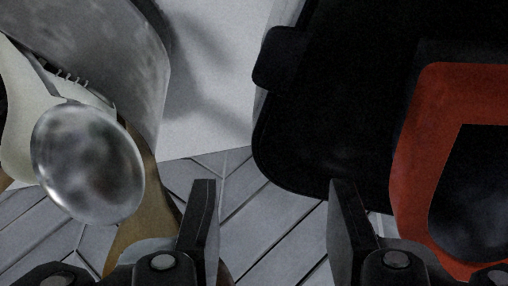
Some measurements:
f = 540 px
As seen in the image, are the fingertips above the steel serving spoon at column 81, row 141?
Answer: No.
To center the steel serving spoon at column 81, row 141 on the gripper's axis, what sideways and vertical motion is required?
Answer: It's 8.8 cm left and 2.4 cm down in the gripper's frame.
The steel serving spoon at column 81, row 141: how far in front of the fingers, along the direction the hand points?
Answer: Something like 11.0 cm.
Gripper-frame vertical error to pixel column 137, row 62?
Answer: The TCP, moving up or down in the gripper's frame to center on pixel column 137, row 62, needs to go 2.1 cm down.
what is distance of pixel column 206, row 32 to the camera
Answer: It's roughly 48.8 cm from the lens.
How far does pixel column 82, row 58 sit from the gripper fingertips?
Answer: 24.0 cm, roughly.
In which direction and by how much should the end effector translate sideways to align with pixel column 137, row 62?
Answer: Around 9.1 cm left.
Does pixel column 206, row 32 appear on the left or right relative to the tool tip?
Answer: I'm going with left.
